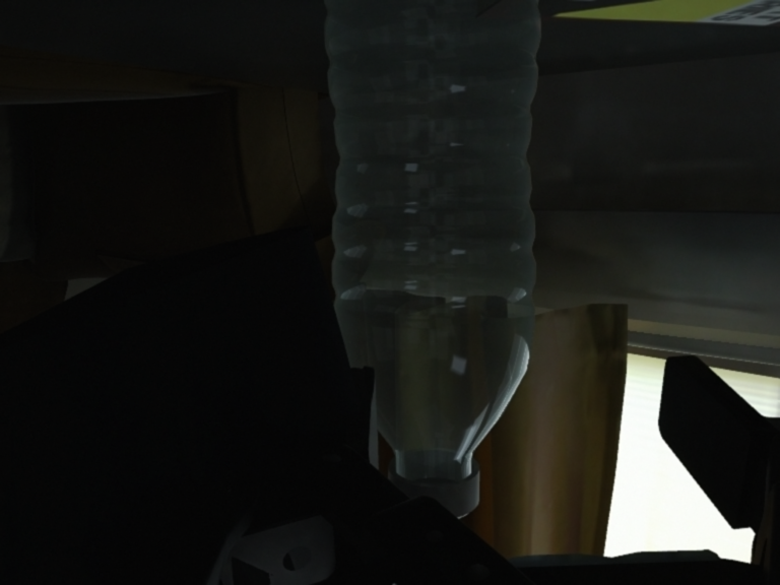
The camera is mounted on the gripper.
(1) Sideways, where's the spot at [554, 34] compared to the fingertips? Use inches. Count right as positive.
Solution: 3
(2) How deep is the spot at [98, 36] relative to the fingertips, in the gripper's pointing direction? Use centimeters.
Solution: 31
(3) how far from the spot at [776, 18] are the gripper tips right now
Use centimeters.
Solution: 30
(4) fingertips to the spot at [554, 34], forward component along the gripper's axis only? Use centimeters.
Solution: 32
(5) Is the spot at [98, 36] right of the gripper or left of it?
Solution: left
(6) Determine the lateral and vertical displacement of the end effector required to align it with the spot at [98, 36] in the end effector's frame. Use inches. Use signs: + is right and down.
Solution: (-8, -4)
